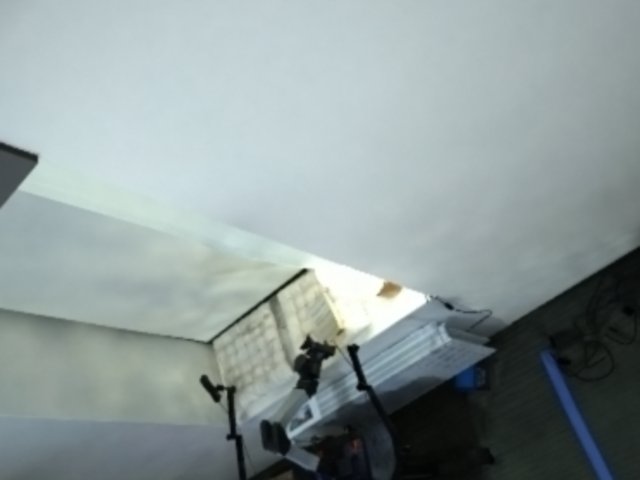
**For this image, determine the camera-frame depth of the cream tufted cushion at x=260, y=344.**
3.13 m

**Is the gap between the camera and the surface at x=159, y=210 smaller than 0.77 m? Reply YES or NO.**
NO

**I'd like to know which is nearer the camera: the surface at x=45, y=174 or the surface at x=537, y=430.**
The surface at x=45, y=174

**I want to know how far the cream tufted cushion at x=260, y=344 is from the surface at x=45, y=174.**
1.64 m

